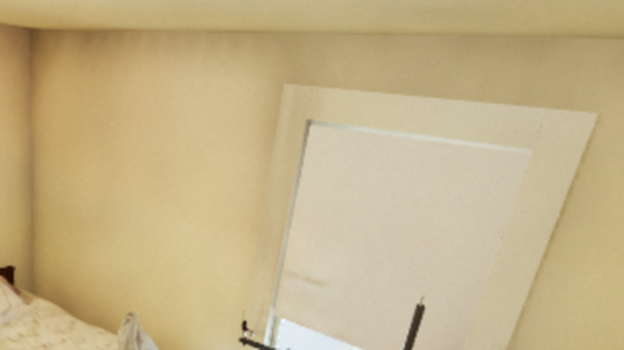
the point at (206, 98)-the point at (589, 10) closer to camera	The point at (589, 10)
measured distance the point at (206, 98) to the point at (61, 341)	1.5 meters
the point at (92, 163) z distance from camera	2.9 meters
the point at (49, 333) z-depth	2.5 meters
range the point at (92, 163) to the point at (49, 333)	1.1 meters
